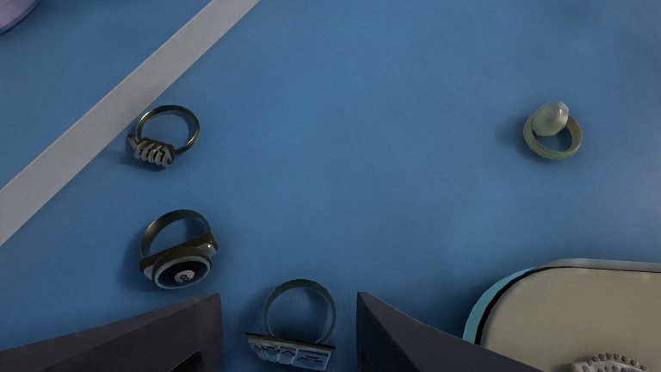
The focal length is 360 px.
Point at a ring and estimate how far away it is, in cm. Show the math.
Position in the image: (274, 346)
Endpoints: (262, 314), (334, 329)
Apparent span = √((334 − 262)² + (329 − 314)²) = 74 px
Actual span ≈ 1.9 cm
Distance from the camera = focal length × actual span ÷ apparent span = 360 × 1.9 ÷ 74 = 9.2 cm
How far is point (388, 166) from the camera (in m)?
0.117
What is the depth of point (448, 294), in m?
0.103
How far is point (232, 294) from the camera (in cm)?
10.3
